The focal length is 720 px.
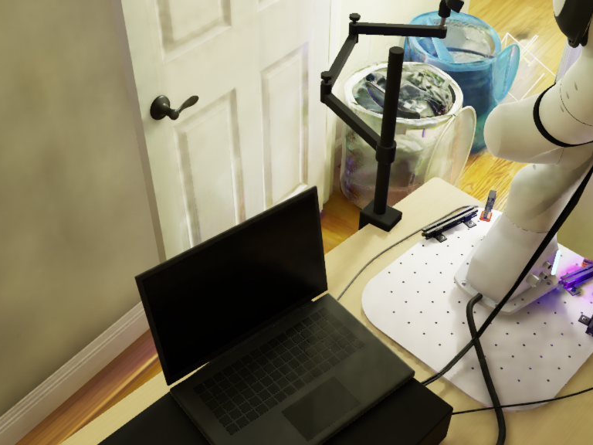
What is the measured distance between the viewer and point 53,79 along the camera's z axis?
5.710 ft

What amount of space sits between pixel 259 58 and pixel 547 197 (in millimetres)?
1090

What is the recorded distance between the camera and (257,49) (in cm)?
210.5

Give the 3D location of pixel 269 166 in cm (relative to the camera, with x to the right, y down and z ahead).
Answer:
(-9.2, -18.9, 244.6)

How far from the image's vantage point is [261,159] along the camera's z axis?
7.810 feet

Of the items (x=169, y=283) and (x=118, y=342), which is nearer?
(x=169, y=283)

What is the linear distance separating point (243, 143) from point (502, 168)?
1387 millimetres

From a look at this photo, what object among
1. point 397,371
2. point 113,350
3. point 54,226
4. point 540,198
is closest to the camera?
point 397,371

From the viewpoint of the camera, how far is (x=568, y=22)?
0.978 meters

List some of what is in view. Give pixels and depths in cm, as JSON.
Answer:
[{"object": "laptop", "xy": [284, 377], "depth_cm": 120.2}]

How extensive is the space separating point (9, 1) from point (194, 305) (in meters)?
0.853

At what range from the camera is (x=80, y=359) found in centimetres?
227.3

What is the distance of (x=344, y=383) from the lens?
3.910 feet

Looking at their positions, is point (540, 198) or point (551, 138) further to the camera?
point (540, 198)

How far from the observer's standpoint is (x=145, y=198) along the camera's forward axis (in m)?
2.205

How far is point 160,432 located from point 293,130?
4.866 ft

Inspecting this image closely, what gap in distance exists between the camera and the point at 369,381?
3.920 feet

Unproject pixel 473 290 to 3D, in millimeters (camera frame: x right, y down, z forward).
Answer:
(355, 135, 1434)
